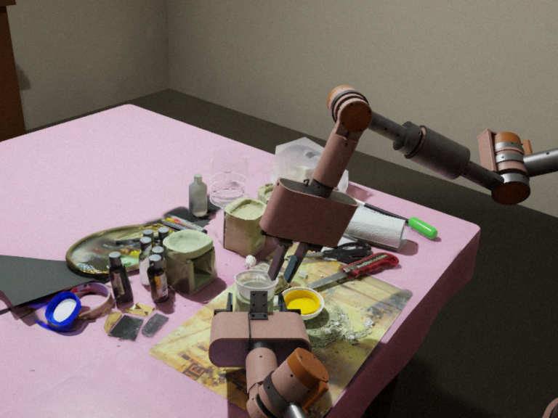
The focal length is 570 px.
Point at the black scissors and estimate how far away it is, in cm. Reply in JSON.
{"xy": [336, 252], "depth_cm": 121.2}
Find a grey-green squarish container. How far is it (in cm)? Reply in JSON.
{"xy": [192, 252], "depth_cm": 104.9}
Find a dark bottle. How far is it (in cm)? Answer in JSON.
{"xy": [124, 284], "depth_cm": 103.4}
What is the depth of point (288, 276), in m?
0.966
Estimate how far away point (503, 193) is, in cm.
97.5
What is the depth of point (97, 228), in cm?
125.3
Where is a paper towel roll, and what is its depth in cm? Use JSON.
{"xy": [378, 224], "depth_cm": 124.9}
